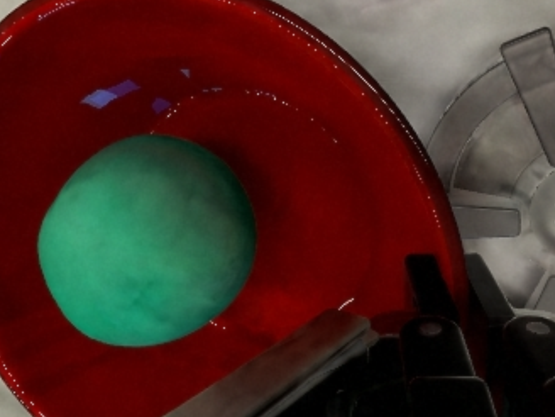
[INFO] estimated depth of the green ball at pixel [127, 219] (cm): 17.4
[INFO] measured distance the green ball at pixel [127, 219] to the spot at [76, 365] (cm): 7.9
[INFO] estimated depth of the spot at [315, 129] (cm): 20.2
[INFO] the spot at [545, 177] camera distance (cm): 24.3
[INFO] viewer distance to the spot at [511, 24] (cm): 24.3
